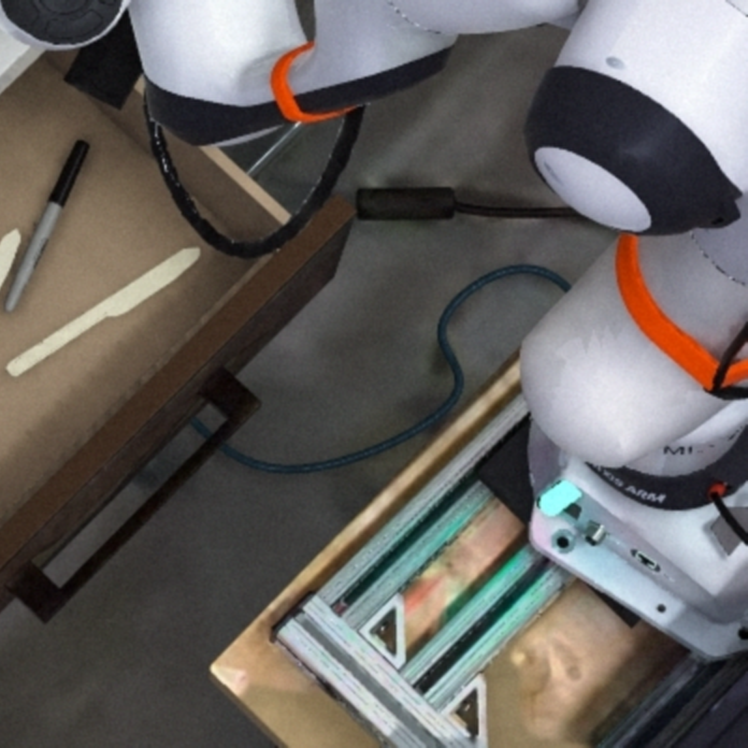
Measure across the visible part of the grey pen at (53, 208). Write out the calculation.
Actual size ~ 13.6 cm
Edge pixels: (5, 312), (84, 142)
Size in the image = sqrt((84 - 5)**2 + (312 - 142)**2) = 187 px
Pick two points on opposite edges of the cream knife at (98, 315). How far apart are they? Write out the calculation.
Actual size ~ 16.3 cm
Edge pixels: (9, 374), (199, 250)
Size in the image = sqrt((199 - 9)**2 + (374 - 250)**2) = 227 px
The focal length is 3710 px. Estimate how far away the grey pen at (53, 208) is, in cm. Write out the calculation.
Depth = focal length * actual size / size in the image = 3710 * 13.6 / 187 = 269.8 cm
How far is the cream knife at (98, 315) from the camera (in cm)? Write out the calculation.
Depth = focal length * actual size / size in the image = 3710 * 16.3 / 227 = 266.4 cm
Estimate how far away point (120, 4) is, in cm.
209.4
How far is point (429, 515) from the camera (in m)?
2.500
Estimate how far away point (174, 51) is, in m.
2.148
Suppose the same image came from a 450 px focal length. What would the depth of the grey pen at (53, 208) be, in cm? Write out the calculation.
Depth = focal length * actual size / size in the image = 450 * 13.6 / 187 = 32.7 cm
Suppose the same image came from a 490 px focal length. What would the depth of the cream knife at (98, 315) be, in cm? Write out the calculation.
Depth = focal length * actual size / size in the image = 490 * 16.3 / 227 = 35.2 cm
